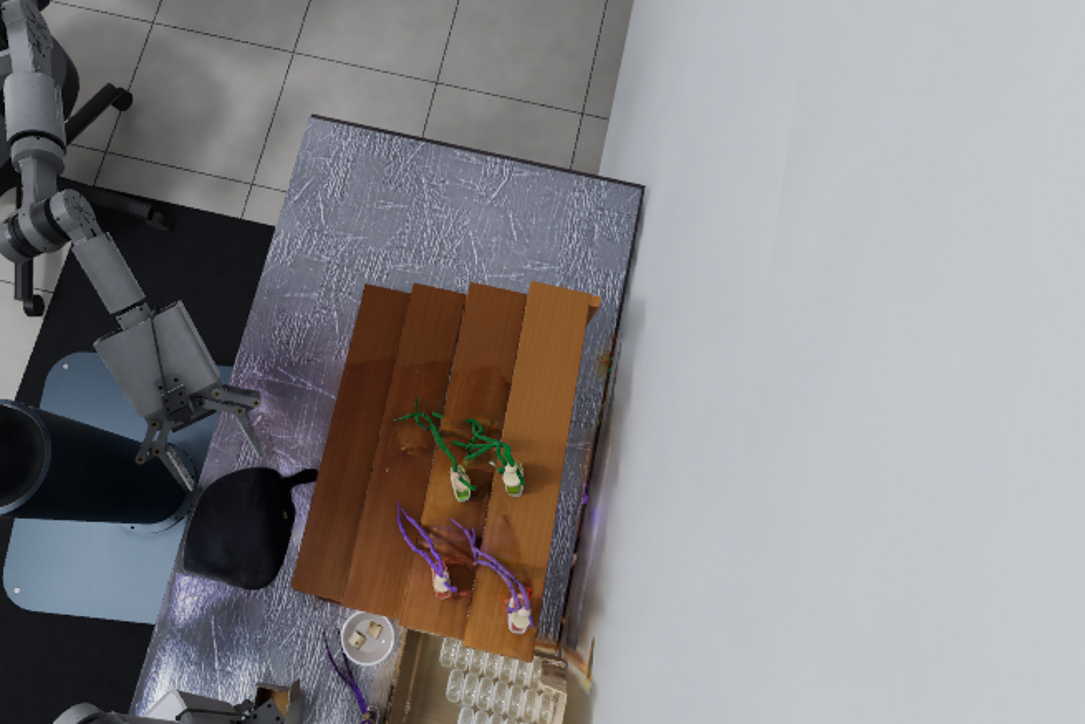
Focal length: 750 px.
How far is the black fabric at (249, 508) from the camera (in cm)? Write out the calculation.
True size ≈ 16.4 cm
Endpoints: (220, 583), (266, 467)
Apparent size = sqrt((266 - 220)^2 + (583 - 467)^2) = 125 px
Distance = focal length * true size / apparent size = 750 * 16.4 / 125 = 98.4 cm
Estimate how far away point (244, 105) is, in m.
1.997
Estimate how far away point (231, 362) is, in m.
1.838
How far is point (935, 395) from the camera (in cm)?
32.7
